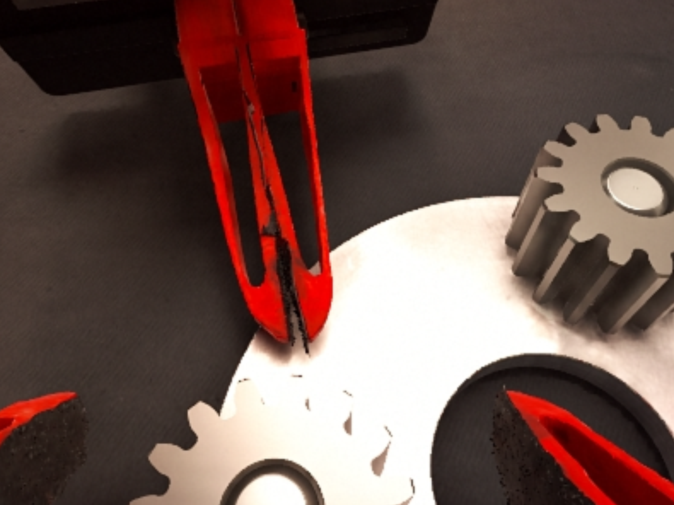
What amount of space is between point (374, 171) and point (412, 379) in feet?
0.215

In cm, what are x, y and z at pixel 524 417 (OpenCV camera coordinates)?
(2.5, 2.2, 7.4)

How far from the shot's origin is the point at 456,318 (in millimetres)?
126

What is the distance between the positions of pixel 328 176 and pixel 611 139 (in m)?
0.074

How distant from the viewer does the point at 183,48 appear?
0.391 ft

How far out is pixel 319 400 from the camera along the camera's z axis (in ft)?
0.383

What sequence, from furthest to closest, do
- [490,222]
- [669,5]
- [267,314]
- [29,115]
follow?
[669,5]
[29,115]
[490,222]
[267,314]

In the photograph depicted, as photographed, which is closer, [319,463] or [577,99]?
[319,463]

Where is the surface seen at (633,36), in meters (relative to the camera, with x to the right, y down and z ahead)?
(0.103, -0.075, 0.192)

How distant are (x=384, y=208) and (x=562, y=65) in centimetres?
8.5

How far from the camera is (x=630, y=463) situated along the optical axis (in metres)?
0.061

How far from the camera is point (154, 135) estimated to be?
16.9 centimetres

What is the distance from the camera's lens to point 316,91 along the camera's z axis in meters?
0.179

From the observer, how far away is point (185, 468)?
0.085 m

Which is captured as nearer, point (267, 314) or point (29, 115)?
point (267, 314)

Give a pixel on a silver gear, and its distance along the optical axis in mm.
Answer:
(610, 263), 103 mm

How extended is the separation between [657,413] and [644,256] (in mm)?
34

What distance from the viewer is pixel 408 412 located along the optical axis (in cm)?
11.5
